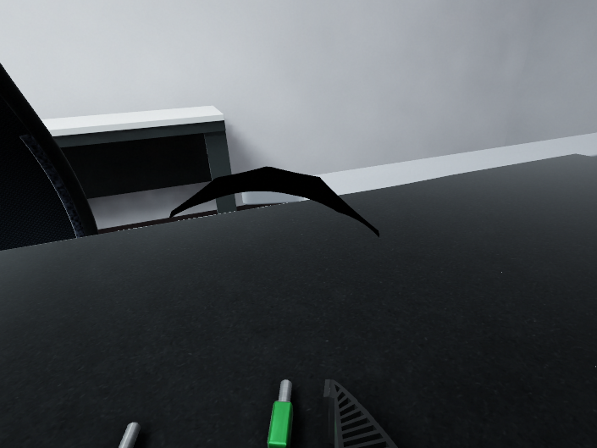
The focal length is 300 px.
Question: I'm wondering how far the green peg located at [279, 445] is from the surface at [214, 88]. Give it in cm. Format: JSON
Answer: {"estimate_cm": 194.9}

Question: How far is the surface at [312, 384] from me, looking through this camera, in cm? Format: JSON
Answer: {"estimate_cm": 13.8}

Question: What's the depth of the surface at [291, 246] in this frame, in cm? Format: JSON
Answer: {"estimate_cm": 25.0}

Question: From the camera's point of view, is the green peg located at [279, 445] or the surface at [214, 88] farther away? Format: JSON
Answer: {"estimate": "surface at [214, 88]"}

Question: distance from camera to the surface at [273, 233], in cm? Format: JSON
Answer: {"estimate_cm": 27.1}

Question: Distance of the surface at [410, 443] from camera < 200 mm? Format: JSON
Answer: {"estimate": true}

